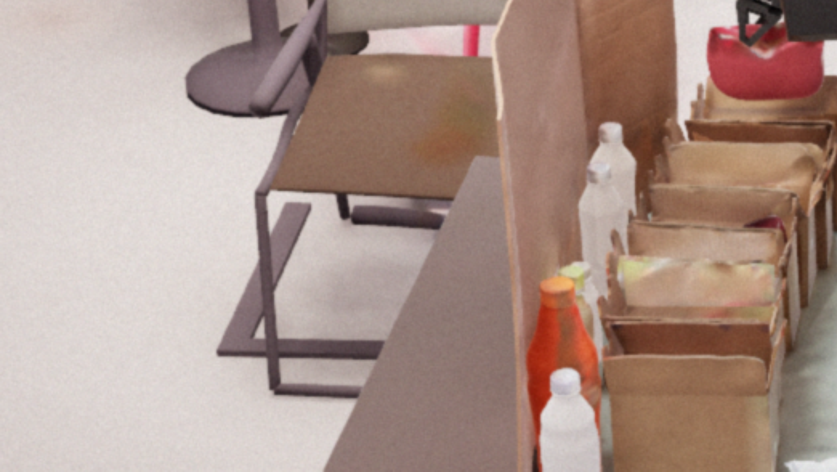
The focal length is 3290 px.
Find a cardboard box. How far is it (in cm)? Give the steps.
Position in the image: (667, 400)
Opposite edges: (609, 395), (777, 395)
Apparent size = 777 - 609 = 168 px
Real size ≈ 22.1 cm
Distance = focal length * real size / apparent size = 3290 * 22.1 / 168 = 432.8 cm
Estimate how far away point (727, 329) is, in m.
4.258
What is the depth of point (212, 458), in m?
5.387
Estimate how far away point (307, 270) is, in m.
5.941
